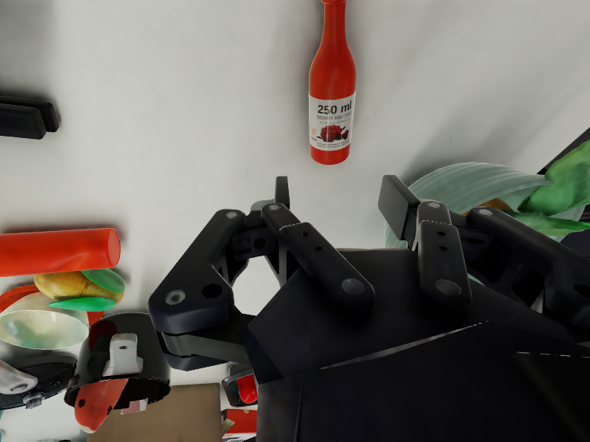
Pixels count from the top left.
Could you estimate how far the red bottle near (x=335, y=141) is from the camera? around 20.3 cm
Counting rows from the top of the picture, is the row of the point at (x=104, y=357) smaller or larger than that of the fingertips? larger
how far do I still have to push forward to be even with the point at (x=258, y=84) around 6.3 cm
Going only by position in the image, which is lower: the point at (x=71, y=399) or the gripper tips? the point at (x=71, y=399)
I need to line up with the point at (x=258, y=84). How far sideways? left 4.7 cm
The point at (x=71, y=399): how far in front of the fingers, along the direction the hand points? around 0.7 cm
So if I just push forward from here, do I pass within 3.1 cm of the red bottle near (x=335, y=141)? yes
